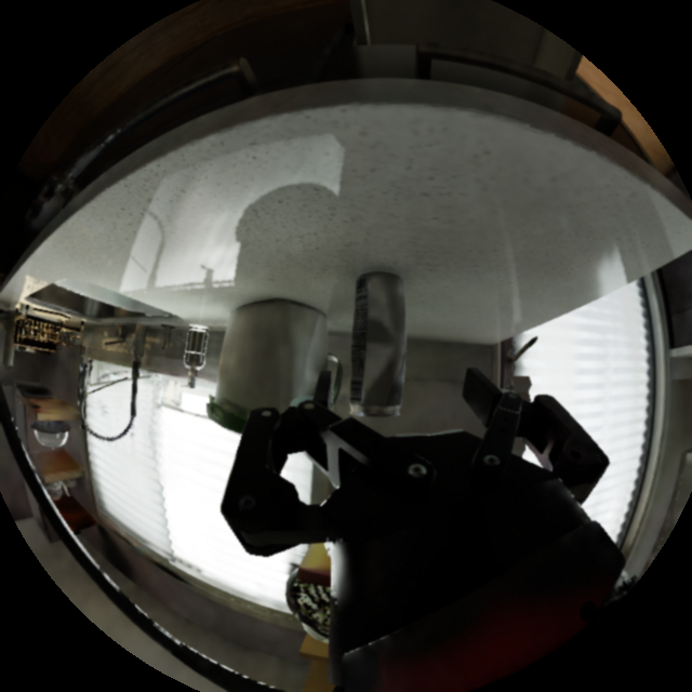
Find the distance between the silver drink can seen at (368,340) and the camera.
Roughly 0.267m.
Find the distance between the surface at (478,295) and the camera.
Roughly 0.312m.
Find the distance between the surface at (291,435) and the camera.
Roughly 0.105m.
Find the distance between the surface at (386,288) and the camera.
Roughly 0.265m.
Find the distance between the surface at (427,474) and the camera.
Roughly 0.066m.
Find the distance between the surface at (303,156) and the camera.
Roughly 0.120m.
